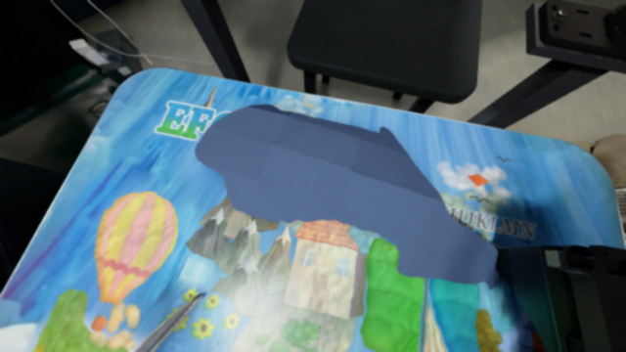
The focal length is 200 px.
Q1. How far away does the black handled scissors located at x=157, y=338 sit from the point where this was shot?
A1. 177 millimeters.

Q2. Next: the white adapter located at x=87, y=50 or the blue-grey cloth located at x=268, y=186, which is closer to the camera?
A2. The blue-grey cloth.

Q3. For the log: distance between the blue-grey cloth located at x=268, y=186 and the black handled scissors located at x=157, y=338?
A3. 162 millimeters.

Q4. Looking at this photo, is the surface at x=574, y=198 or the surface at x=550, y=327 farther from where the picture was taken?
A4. The surface at x=574, y=198.

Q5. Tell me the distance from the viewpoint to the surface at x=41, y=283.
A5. 197 millimeters.

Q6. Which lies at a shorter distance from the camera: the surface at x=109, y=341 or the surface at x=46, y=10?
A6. The surface at x=109, y=341.

